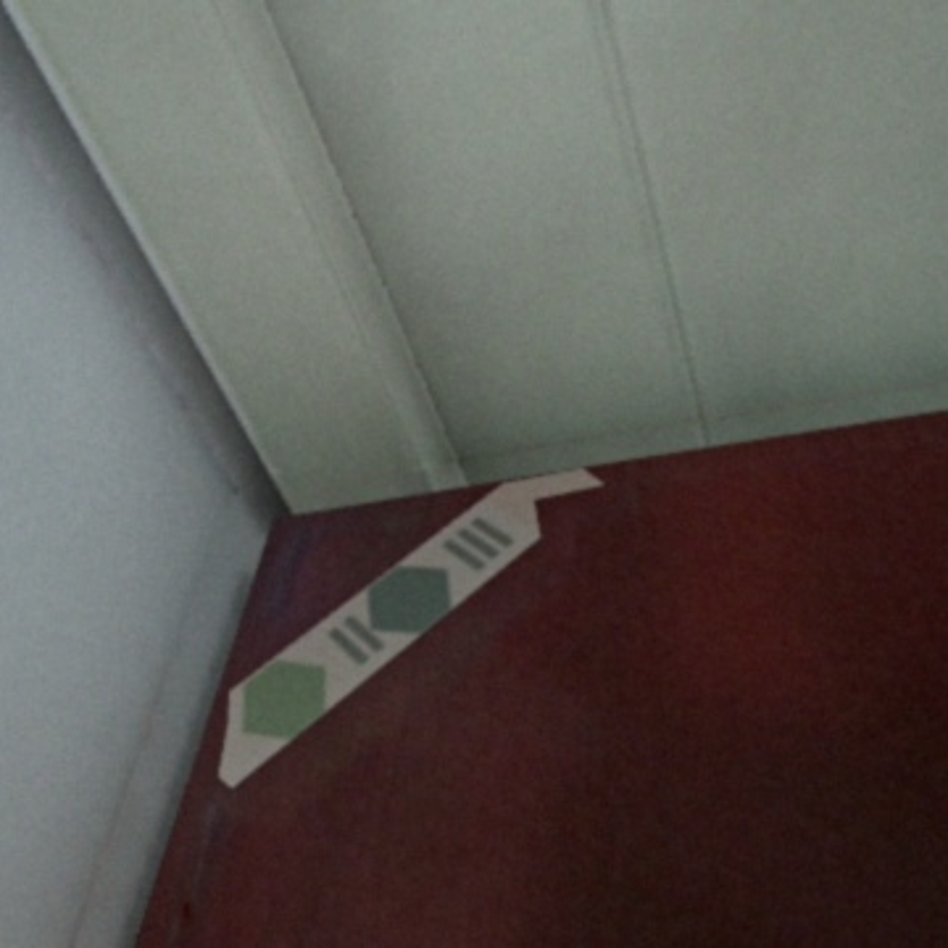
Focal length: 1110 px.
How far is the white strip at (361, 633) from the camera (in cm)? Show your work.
Physical span ≈ 15.1 cm
Edge pixels: (224, 745), (561, 471)
Span in pixels = sqrt((561 - 224)^2 + (745 - 471)^2) = 434 px
Depth = focal length * physical span / span in pixels = 1110 * 15.1 / 434 = 38.6 cm
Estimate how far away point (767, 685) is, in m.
0.312
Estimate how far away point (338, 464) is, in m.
0.463
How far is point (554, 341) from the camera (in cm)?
41.7
